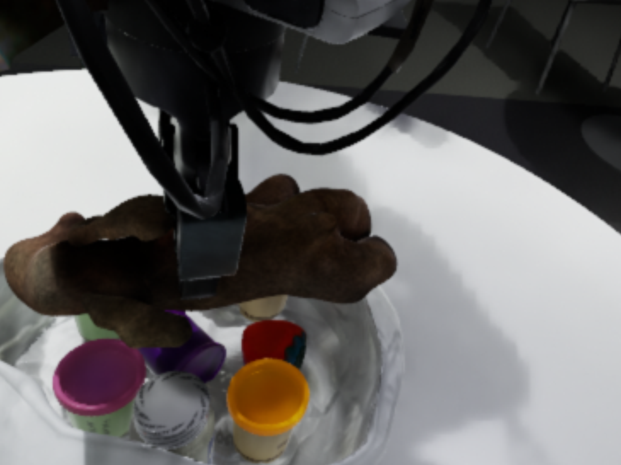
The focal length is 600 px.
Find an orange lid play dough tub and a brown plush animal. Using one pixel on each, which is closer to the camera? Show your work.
Orange lid play dough tub: pixel (259, 453), depth ~ 38.0 cm
Brown plush animal: pixel (97, 269), depth ~ 30.9 cm
Depths: 30.9 < 38.0
Closer: brown plush animal
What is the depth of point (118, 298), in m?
0.304
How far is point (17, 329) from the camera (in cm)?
41.9
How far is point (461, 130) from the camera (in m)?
2.264
